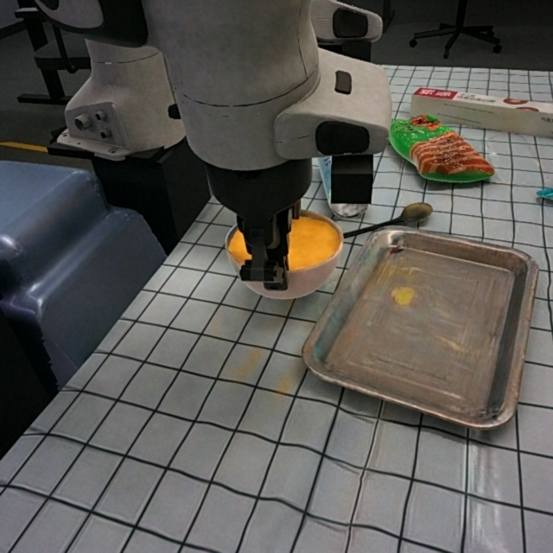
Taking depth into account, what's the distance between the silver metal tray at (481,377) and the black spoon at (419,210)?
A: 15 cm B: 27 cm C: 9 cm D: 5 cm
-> B
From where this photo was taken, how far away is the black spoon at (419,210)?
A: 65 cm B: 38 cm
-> A
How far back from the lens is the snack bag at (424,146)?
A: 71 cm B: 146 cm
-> A
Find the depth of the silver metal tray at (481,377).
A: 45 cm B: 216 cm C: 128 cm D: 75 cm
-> A
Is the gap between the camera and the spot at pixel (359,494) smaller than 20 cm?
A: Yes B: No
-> B
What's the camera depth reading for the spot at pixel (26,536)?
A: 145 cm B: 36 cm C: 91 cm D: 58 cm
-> B
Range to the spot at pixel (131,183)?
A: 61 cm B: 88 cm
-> B
